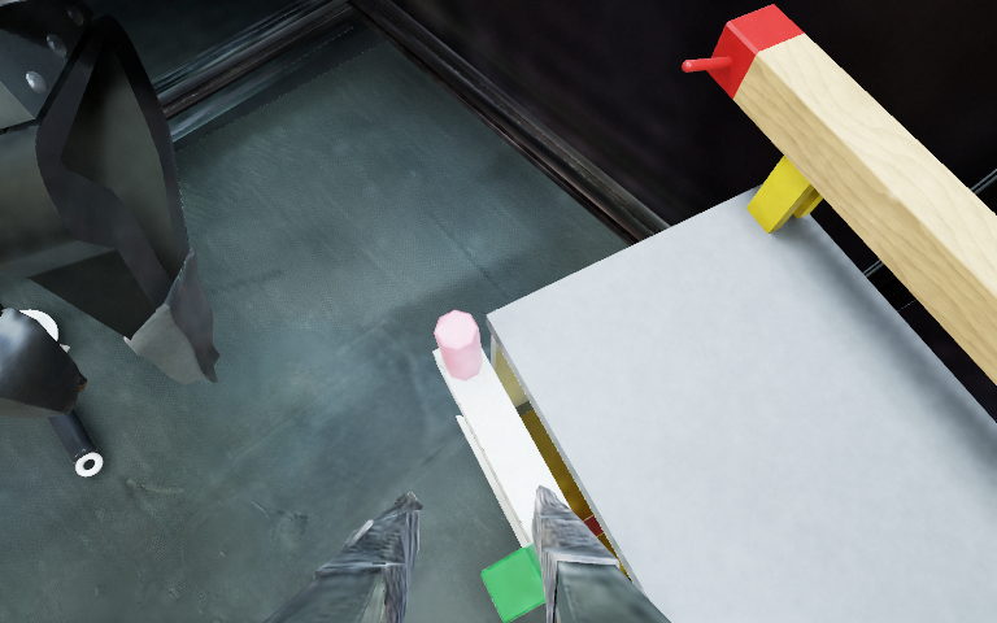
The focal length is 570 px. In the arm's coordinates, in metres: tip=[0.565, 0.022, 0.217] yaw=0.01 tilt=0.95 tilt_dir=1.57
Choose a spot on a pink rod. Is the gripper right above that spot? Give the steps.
Pink rod: pixel (455, 351)
Where the gripper would land: (481, 537)
Offset right in the picture ≈ -0.008 m
Offset up in the picture ≈ 0.041 m
Picture right, in the arm's axes = (cos(yaw), sin(yaw)) = (cos(0.01), sin(0.01)) = (1.000, 0.010)
Picture up, in the arm's axes = (-sin(yaw), cos(yaw)) = (-0.010, 1.000)
Move = offset right × picture right + offset up × picture up = -0.008 × (1.000, 0.010) + 0.041 × (-0.010, 1.000) = (-0.008, 0.041) m
New position = tip + move = (0.565, 0.022) + (-0.008, 0.041) = (0.557, 0.063) m
Distance to move = √((-0.008)² + 0.041²) = 0.042 m
Lined up (within 0.02 m)? 0.042 ≥ 0.02, so no
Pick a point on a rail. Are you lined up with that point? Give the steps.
Rail: pixel (809, 121)
Where the gripper would land: (481, 537)
Offset right in the picture ≈ 0.097 m
Offset up in the picture ≈ 0.106 m
Picture right, in the arm's axes = (cos(yaw), sin(yaw)) = (cos(0.01), sin(0.01)) = (1.000, 0.010)
Picture up, in the arm's axes = (-sin(yaw), cos(yaw)) = (-0.010, 1.000)
Move = offset right × picture right + offset up × picture up = 0.097 × (1.000, 0.010) + 0.106 × (-0.010, 1.000) = (0.096, 0.107) m
New position = tip + move = (0.565, 0.022) + (0.096, 0.107) = (0.661, 0.129) m
Distance to move = √(0.096² + 0.107²) = 0.144 m
Lined up (within 0.02 m)? 0.144 ≥ 0.02, so no
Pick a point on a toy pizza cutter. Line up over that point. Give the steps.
Toy pizza cutter: pixel (75, 439)
Where the gripper would land: (481, 537)
Offset right in the picture ≈ -0.224 m
Offset up in the picture ≈ 0.049 m
Picture right, in the arm's axes = (cos(yaw), sin(yaw)) = (cos(0.01), sin(0.01)) = (1.000, 0.010)
Picture up, in the arm's axes = (-sin(yaw), cos(yaw)) = (-0.010, 1.000)
Move = offset right × picture right + offset up × picture up = -0.224 × (1.000, 0.010) + 0.049 × (-0.010, 1.000) = (-0.224, 0.047) m
New position = tip + move = (0.565, 0.022) + (-0.224, 0.047) = (0.341, 0.069) m
Distance to move = √((-0.224)² + 0.047²) = 0.229 m
Lined up to begin with (within 0.02 m)? 0.229 ≥ 0.02, so no
